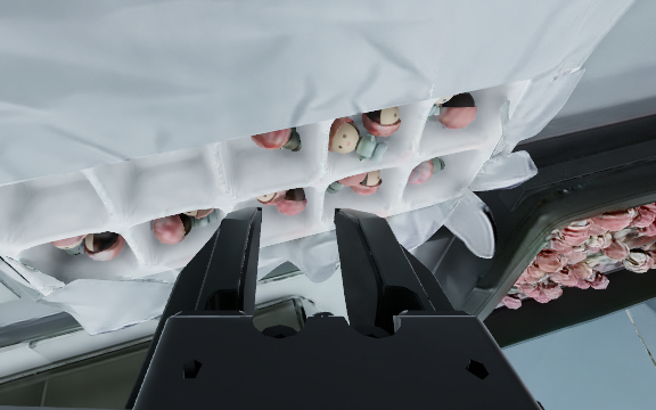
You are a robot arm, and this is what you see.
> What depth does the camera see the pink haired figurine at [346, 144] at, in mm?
About 168 mm
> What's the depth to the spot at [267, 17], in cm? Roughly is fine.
About 10 cm
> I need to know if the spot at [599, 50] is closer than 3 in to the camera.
No
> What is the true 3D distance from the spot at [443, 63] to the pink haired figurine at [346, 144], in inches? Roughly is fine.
About 2 in
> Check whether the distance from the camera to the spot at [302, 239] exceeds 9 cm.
Yes
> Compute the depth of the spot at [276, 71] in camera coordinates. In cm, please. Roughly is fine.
About 11 cm
